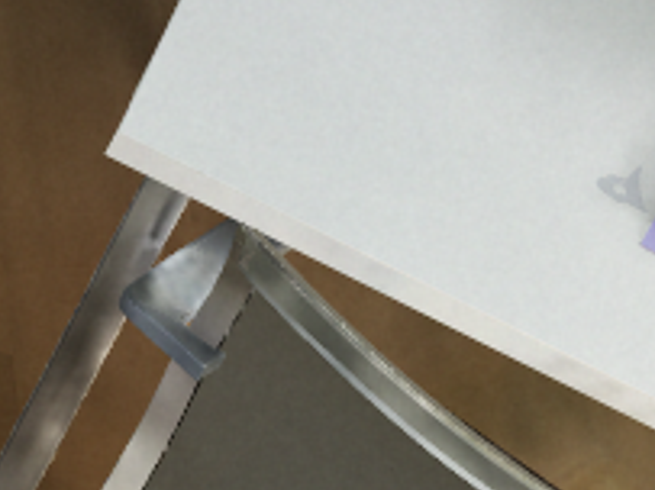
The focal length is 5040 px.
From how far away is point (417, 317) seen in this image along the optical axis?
4.48m

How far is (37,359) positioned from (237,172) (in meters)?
1.03

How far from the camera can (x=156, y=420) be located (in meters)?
3.20

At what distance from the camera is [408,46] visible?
11.155ft

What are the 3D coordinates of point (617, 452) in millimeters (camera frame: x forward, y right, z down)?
(4453, 256, 184)

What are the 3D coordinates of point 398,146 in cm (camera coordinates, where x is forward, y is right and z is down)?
(330.6, 4.6, -6.4)

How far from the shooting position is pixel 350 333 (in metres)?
2.97

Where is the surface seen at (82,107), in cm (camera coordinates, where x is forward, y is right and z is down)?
(451.4, -21.8, -12.2)

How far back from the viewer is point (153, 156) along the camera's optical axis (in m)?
3.19

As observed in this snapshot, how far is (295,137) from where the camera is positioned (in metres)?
3.27

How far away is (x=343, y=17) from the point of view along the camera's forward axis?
339.4cm

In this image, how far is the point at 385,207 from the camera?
324.7cm

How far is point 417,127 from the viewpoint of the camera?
3332mm
